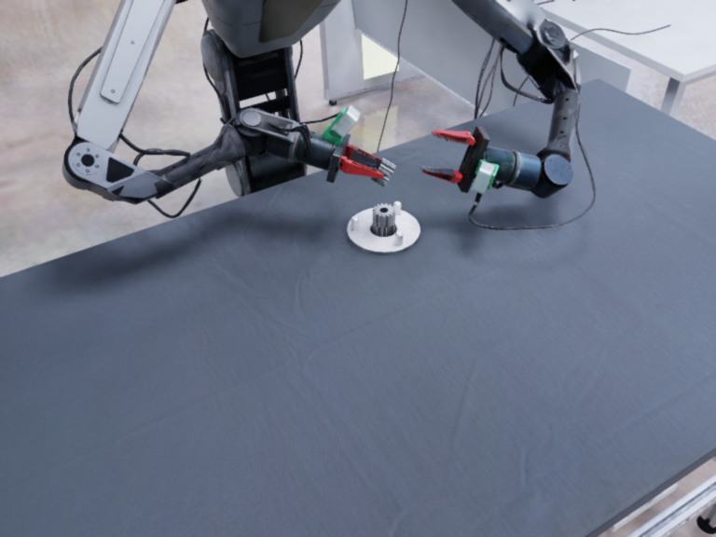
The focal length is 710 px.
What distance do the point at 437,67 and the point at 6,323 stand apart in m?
2.093

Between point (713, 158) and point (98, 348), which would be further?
point (713, 158)

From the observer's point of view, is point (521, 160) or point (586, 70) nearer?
point (521, 160)

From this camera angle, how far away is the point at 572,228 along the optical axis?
4.379 feet

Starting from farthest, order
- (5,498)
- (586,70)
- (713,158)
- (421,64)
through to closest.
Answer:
(421,64) → (586,70) → (713,158) → (5,498)

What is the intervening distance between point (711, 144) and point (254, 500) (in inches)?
49.54

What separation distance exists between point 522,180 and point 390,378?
0.452 meters

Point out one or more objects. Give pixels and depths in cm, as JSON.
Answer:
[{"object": "silver carrier plate", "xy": [361, 234], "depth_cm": 131.4}]

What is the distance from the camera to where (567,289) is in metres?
1.208

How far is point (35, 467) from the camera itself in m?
0.952

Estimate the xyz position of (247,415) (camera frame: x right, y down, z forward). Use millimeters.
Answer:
(-159, 211, 1014)

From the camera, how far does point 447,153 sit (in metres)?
1.540

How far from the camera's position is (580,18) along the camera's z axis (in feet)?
8.025

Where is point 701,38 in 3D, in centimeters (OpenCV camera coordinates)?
(112.3, -75.1, 230.9)

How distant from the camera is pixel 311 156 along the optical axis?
47.14 inches

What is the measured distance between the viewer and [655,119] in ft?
5.387

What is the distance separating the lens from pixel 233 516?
2.939ft

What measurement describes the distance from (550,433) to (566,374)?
0.116 metres
